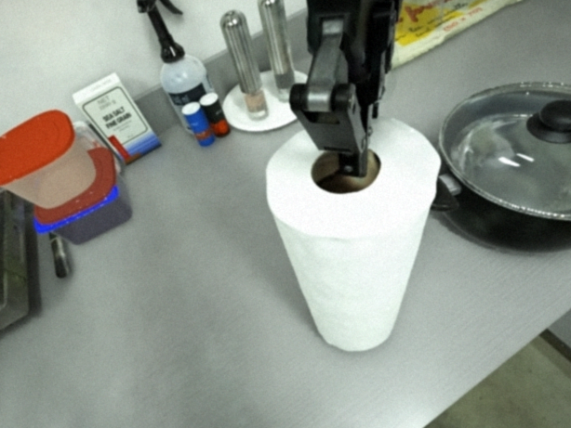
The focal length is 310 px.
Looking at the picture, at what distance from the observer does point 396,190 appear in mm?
176

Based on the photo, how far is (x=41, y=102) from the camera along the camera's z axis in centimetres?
61.4

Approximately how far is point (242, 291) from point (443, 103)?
552 millimetres

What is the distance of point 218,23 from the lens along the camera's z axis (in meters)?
0.708

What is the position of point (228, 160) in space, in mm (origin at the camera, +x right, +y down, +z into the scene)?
(-126, -117, 670)

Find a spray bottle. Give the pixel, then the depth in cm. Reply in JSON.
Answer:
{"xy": [192, 84], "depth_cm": 64.0}

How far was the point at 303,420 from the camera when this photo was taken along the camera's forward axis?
0.371 m

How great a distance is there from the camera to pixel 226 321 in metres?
0.460

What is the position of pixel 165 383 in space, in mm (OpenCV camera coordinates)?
(-173, 244, 421)

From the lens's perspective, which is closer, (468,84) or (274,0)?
(274,0)

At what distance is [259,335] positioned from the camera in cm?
43.9

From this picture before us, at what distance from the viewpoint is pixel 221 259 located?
1.725ft

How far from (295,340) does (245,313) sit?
8.6 centimetres

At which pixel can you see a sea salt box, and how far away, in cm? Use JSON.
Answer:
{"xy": [136, 140], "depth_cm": 69.7}

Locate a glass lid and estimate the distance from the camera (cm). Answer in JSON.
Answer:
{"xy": [511, 134], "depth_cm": 40.9}

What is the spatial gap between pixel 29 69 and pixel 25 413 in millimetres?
599

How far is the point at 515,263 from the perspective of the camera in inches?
17.35

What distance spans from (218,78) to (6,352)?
705mm

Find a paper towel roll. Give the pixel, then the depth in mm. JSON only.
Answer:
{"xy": [337, 258], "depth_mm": 186}

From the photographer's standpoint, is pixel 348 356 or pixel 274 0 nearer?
pixel 348 356
